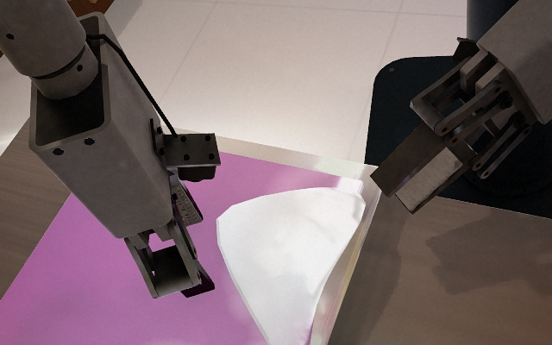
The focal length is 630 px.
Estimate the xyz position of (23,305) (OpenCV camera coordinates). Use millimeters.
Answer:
(-209, 110, 519)

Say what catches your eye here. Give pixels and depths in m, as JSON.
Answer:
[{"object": "white curved sheet", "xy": [264, 246], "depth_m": 0.486}]

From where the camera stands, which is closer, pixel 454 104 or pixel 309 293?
pixel 309 293

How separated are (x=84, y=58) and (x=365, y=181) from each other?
27.4cm

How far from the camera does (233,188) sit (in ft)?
1.777

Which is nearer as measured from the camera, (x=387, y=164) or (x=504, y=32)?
(x=504, y=32)

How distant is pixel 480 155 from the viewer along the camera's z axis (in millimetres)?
472

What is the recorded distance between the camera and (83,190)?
1.115 ft

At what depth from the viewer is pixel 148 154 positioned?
1.210 feet

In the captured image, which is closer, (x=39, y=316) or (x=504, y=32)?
(x=504, y=32)

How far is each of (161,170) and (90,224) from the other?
0.193 meters

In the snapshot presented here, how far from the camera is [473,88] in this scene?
1.455 ft

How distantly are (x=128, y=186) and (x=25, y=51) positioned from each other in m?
0.090

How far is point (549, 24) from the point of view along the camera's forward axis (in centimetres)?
40.3

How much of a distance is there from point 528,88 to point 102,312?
361 millimetres

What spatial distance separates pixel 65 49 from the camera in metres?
0.306

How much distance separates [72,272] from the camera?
52.8 cm

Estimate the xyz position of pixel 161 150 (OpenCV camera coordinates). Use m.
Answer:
(-0.070, -0.014, 0.385)
